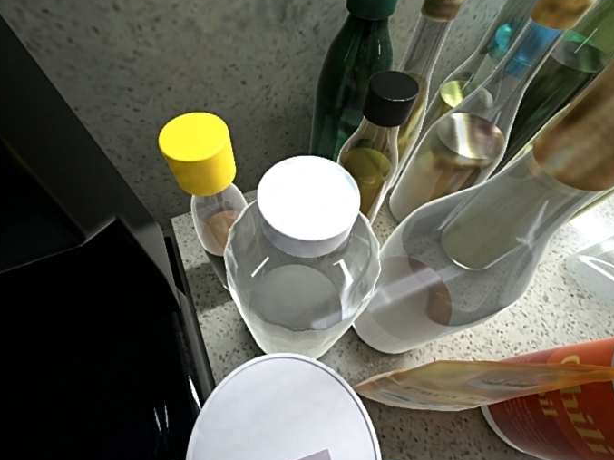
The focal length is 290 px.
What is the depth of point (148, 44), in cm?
19.9
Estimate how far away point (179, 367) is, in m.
0.225
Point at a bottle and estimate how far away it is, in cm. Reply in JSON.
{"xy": [476, 127], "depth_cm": 22.9}
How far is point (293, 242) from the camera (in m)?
0.110
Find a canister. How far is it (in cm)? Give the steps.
Pixel: (285, 432)
Edge pixels: (186, 459), (380, 459)
Size in pixels = 380 - 186 = 194 px
Physical size: about 8.6 cm
Depth = focal length * physical size / size in pixels = 290 * 8.6 / 194 = 12.9 cm
